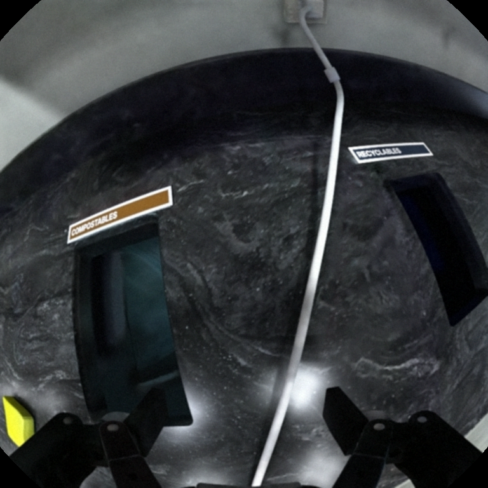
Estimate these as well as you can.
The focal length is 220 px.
relative position of the spot at pixel 217,87 wrt fingertips in gripper coords
41 millimeters to the left, 346 millimeters up and 121 millimeters forward
Measure the gap from the fingertips to the spot at pixel 279,166.
250 millimeters
left or right for the spot at pixel 253,52
Right
